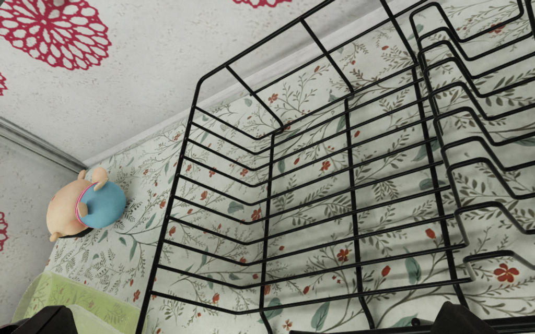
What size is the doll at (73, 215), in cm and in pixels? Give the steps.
Physical size ≈ 15.5 cm
Edges: (50, 235), (114, 183)
Apparent size = √((114 − 50)² + (235 − 183)²) = 82 px
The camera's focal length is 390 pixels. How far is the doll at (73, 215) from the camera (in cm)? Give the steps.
Depth = focal length × physical size ÷ apparent size = 390 × 15.5 ÷ 82 = 73.7 cm
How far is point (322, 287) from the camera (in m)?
0.378
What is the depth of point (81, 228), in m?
0.700
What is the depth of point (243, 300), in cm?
43.6
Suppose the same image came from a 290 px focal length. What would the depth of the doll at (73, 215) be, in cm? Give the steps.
Depth = focal length × physical size ÷ apparent size = 290 × 15.5 ÷ 82 = 54.8 cm
